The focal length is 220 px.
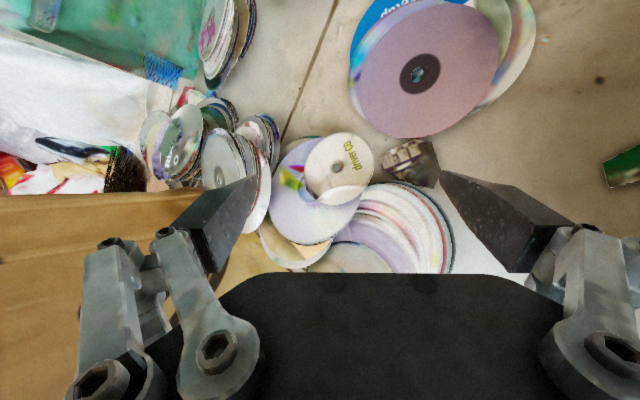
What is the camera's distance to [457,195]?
0.348 ft

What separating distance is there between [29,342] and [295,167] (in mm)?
241

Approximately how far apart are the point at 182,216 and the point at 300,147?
20.8 centimetres

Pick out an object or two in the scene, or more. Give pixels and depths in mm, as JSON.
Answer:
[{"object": "small white disc", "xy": [352, 180], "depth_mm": 219}]

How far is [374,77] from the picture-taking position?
238 mm

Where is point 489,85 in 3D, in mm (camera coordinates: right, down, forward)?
(140, -94, 183)

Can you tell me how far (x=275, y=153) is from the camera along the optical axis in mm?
287

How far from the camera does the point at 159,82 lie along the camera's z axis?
1.188 feet

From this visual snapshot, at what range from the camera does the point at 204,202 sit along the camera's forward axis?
0.09 m

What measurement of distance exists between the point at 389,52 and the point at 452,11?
0.06 m

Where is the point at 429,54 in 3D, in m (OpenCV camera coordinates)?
(0.102, -0.136, 0.208)

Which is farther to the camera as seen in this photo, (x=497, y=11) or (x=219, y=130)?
(x=219, y=130)

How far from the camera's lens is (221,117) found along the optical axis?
371 millimetres

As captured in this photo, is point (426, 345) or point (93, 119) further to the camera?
point (93, 119)

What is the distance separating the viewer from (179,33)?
371mm

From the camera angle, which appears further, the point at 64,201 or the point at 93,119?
the point at 93,119

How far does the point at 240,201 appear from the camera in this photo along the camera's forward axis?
0.330 feet
